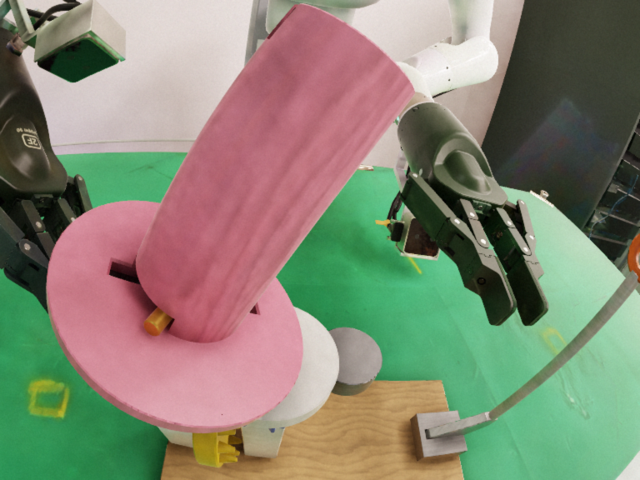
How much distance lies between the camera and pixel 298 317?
0.355ft

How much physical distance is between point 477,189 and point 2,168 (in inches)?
12.40

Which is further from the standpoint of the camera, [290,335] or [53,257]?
[290,335]

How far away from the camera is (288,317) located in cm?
8.9

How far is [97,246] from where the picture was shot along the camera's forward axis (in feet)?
0.20

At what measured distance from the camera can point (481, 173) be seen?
0.23 meters

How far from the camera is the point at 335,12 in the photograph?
1.674 feet

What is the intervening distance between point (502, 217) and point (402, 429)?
0.547 ft

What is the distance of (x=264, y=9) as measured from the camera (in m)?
0.80

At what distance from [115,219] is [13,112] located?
15.8 centimetres

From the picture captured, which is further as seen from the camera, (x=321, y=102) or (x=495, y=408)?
(x=495, y=408)

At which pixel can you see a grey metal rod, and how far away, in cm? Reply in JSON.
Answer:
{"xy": [469, 424], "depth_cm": 15.7}

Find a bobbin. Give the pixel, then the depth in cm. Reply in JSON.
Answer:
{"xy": [255, 149], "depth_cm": 4.3}

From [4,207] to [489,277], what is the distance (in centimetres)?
28.2

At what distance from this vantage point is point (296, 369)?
7.4 cm

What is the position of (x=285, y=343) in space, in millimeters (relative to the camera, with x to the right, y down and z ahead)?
(-9, 28, 80)

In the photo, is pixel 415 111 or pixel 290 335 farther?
pixel 415 111

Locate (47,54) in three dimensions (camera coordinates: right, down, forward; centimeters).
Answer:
(-15.0, -10.2, 10.1)

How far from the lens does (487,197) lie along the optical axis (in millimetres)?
217

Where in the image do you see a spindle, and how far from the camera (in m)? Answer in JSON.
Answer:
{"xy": [159, 321], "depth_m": 0.054}
